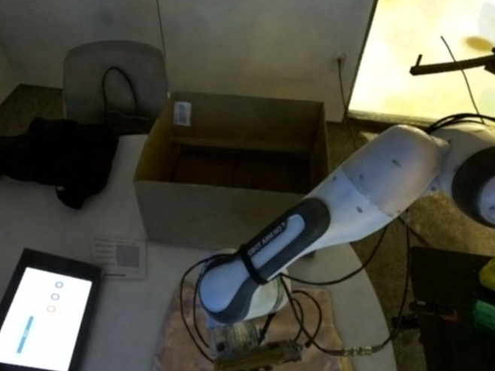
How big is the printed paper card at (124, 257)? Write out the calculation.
True size ≈ 14.4 cm
Opposite edges: (92, 256), (145, 258)
Size in the image = √((145 − 92)² + (258 − 256)²) = 53 px
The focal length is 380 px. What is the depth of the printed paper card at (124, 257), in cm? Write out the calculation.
Distance = focal length × true size / size in the image = 380 × 14.4 / 53 = 103.2 cm
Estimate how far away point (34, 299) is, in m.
0.88
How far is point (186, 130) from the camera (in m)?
1.20
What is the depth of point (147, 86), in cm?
151.3
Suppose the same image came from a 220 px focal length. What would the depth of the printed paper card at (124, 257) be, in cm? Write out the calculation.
Distance = focal length × true size / size in the image = 220 × 14.4 / 53 = 59.8 cm
